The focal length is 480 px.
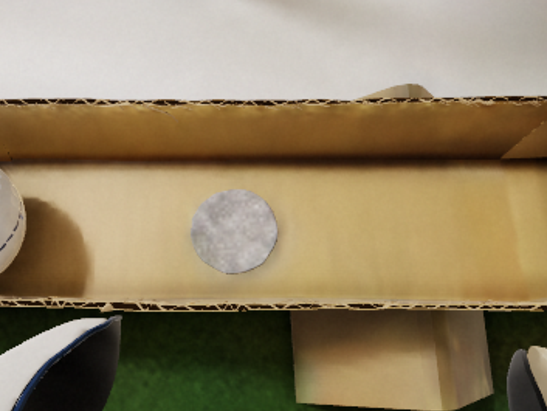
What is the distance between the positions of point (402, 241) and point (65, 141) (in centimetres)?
11.3

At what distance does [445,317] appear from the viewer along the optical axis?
158mm

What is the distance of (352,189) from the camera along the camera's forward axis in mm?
163

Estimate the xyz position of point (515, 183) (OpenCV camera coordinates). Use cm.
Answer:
(7.3, -0.5, 16.4)

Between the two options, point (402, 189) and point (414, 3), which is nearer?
point (402, 189)

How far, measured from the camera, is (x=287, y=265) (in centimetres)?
15.5

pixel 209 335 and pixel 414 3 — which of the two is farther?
pixel 414 3

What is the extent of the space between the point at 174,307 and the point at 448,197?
0.093m

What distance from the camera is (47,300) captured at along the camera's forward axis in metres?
0.127

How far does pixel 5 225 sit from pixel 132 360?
0.219 ft

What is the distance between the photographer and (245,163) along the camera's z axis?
0.541ft

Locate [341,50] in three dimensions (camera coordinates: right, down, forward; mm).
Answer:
(28, -66, 228)

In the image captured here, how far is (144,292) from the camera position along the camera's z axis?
15.1 centimetres

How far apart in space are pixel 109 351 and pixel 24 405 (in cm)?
2.6

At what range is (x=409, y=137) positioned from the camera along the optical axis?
0.509 ft

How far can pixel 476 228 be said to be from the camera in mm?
159

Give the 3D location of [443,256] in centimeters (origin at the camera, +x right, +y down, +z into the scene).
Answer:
(5.1, 1.7, 15.6)

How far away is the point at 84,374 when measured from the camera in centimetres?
5.9

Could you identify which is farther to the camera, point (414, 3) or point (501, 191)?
point (414, 3)

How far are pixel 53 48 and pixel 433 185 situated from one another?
15.8 centimetres
